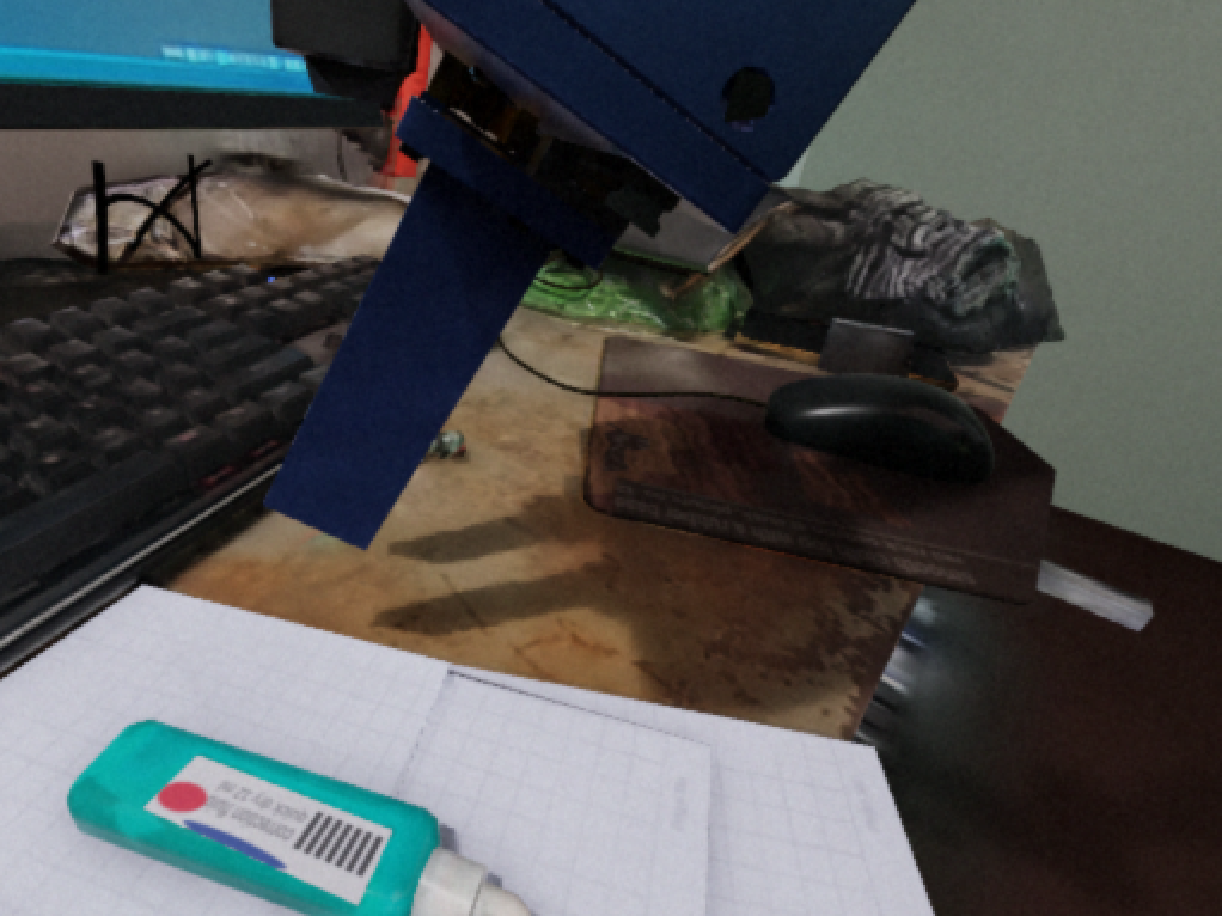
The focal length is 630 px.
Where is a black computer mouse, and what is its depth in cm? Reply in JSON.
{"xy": [912, 441], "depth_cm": 30.8}
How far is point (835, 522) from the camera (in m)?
0.270
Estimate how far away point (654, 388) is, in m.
0.371
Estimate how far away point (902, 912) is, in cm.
14.0
